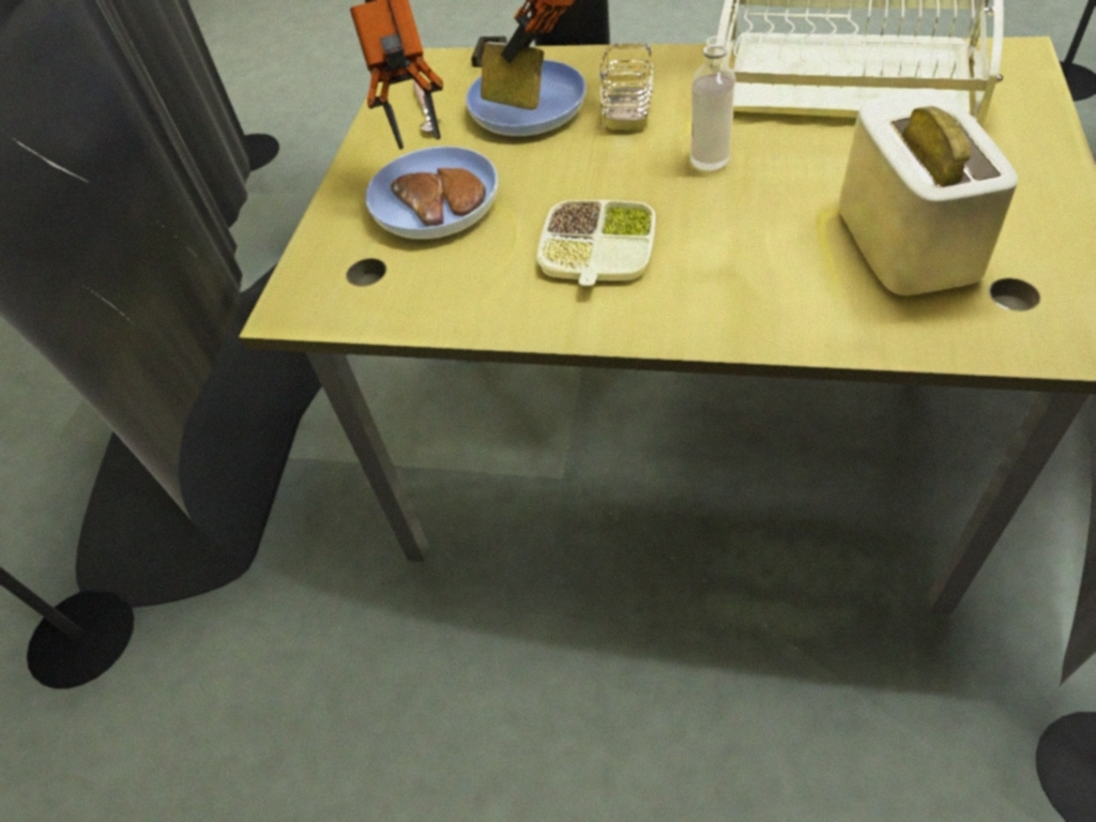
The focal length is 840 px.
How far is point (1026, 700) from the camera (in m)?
1.480
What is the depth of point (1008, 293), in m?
1.124
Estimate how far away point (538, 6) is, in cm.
129.7
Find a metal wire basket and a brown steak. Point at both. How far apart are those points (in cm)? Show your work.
Metal wire basket: pixel (627, 112), depth ≈ 143.7 cm
Brown steak: pixel (420, 191), depth ≈ 132.5 cm
Gap in the image plane ≈ 37.7 cm
Depth gap = 143.7 - 132.5 = 11.2 cm
Total distance = sqrt(gap in the image plane^2 + depth gap^2) = sqrt(37.7^2 + 11.2^2) = 39.3 cm
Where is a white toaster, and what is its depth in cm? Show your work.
Pixel: (898, 234)
Edge pixels: (904, 295), (949, 96)
Size in the image = sqrt((949 - 904)^2 + (295 - 96)^2) = 204 px
Physical size ≈ 26.5 cm
Depth = focal length * physical size / size in the image = 840 * 26.5 / 204 = 109.1 cm
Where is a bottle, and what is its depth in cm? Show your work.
Pixel: (716, 145)
Edge pixels: (711, 170), (714, 36)
Size in the image = sqrt((714 - 711)^2 + (170 - 36)^2) = 134 px
Physical size ≈ 19.6 cm
Depth = focal length * physical size / size in the image = 840 * 19.6 / 134 = 122.9 cm
